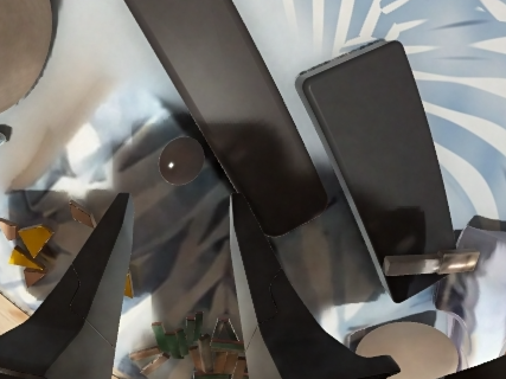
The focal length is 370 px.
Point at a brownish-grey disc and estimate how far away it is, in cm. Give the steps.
Pixel: (175, 162)
Opposite edges: (181, 136), (181, 184)
Apparent size = 184 - 136 = 48 px
True size ≈ 2.1 cm
Depth = focal length × true size / apparent size = 370 × 2.1 / 48 = 16.2 cm
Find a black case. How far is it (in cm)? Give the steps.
Pixel: (258, 128)
Opposite edges: (189, 111), (266, 65)
Apparent size = √((266 - 189)² + (111 - 65)²) = 90 px
True size ≈ 3.5 cm
Depth = focal length × true size / apparent size = 370 × 3.5 / 90 = 14.4 cm
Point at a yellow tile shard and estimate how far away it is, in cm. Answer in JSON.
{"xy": [43, 232], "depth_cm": 16.8}
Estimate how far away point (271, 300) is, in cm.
9.1
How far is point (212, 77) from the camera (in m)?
0.141
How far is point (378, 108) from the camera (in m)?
0.139
